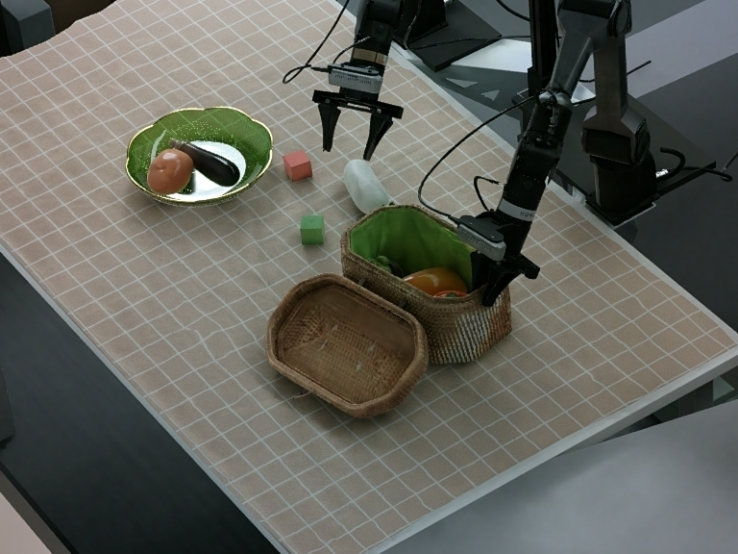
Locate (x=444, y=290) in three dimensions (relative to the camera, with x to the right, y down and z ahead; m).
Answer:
(0.116, 0.021, 4.483)

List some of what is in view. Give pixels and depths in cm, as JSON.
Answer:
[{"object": "green block", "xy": [309, 236], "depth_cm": 464.9}, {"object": "red block", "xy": [293, 162], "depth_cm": 476.8}, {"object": "white radish", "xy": [361, 188], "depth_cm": 467.4}, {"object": "potato", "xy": [167, 166], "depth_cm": 474.0}, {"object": "purple eggplant", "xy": [206, 165], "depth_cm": 477.4}, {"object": "brown basket", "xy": [347, 364], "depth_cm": 438.9}]

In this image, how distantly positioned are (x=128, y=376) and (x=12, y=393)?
1140 mm

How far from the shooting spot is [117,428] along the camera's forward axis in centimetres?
546.6

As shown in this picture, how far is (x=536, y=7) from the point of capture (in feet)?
15.629

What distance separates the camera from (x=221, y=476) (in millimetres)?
4289

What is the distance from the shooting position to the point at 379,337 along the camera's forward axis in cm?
438.8

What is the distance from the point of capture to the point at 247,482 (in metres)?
4.277

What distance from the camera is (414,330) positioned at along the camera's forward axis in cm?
433.9

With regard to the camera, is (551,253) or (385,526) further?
(551,253)

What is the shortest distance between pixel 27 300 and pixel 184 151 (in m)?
1.041

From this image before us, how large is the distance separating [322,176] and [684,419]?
818mm

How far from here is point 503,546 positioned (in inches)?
163.12

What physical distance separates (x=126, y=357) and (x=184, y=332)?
10.0cm

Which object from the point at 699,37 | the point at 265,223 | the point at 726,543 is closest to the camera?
the point at 726,543

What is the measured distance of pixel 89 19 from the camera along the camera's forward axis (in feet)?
16.951

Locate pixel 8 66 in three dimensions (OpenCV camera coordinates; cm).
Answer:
(-62.8, -36.6, 508.3)

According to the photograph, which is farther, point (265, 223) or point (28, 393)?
point (28, 393)
